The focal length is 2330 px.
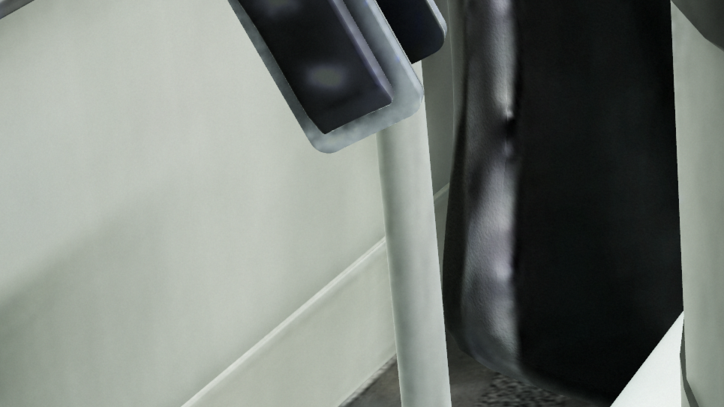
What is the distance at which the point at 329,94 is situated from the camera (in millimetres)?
405

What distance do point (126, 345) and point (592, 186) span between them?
36.0 cm

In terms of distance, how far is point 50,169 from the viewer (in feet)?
5.145

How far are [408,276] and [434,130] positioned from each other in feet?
2.080

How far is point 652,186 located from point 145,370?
1.306ft

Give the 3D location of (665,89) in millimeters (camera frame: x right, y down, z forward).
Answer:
(225, -85, 1731)

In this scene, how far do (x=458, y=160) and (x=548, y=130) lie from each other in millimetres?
99

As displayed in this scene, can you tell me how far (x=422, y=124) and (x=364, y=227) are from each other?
582 millimetres

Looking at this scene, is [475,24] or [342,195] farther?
[342,195]

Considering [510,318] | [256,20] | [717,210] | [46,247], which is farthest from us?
[510,318]

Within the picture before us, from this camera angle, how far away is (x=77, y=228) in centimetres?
160.4

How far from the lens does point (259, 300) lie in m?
1.824

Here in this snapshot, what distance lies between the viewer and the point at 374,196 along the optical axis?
1.957m

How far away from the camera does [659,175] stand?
173.1 cm

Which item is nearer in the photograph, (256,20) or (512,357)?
(256,20)

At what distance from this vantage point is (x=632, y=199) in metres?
1.723

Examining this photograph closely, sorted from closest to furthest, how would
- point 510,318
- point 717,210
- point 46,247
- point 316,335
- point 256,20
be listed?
point 717,210 < point 256,20 < point 46,247 < point 510,318 < point 316,335

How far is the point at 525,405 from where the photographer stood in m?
1.920

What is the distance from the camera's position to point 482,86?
174.1 centimetres

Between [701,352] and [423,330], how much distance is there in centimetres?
123.4

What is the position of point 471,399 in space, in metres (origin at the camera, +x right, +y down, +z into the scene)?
(0.091, 0.163, 1.936)

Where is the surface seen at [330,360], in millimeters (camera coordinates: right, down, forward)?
(-26, 129, 1918)

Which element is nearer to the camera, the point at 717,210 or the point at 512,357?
the point at 717,210
